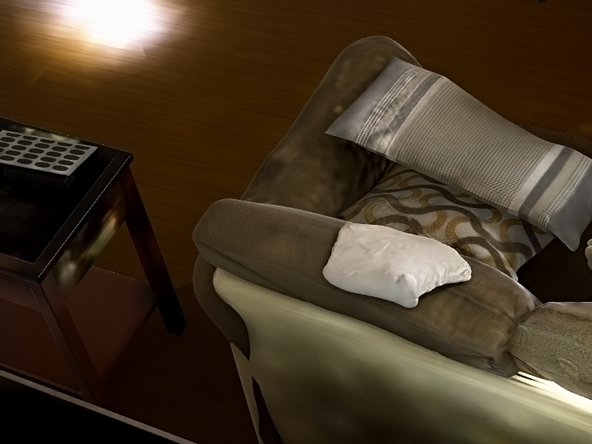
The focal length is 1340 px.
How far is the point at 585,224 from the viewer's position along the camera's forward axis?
2.905m

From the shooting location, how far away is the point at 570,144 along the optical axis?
129.89 inches

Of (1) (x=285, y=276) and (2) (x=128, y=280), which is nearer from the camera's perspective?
(1) (x=285, y=276)

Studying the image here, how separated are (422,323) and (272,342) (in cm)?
44.6

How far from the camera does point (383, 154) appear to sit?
297.6 centimetres

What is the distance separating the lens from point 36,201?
3.184m

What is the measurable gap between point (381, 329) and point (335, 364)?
0.184 meters

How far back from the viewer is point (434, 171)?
9.620 feet

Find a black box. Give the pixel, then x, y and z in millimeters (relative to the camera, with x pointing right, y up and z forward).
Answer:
[54,181], at (-573, 95, 3172)

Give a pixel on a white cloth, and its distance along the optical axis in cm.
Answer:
(391, 269), 255.5 cm

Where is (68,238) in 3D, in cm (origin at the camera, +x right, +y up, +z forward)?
(-52.6, -3.7, 308.5)

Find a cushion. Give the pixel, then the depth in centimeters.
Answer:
(263, 244), 268.6 centimeters

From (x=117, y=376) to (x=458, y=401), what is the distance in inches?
49.97

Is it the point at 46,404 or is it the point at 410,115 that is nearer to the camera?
the point at 410,115

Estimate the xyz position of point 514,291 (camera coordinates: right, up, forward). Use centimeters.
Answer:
(41.8, -13.3, 256.9)

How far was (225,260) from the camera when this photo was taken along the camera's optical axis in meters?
2.753

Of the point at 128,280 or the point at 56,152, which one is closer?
the point at 56,152

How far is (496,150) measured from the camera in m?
2.955

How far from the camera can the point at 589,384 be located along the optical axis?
7.984 feet

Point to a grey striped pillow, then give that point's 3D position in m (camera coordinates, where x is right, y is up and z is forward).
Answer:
(460, 125), at (0.367, 0.215, 3.003)

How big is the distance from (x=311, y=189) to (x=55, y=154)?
678 mm
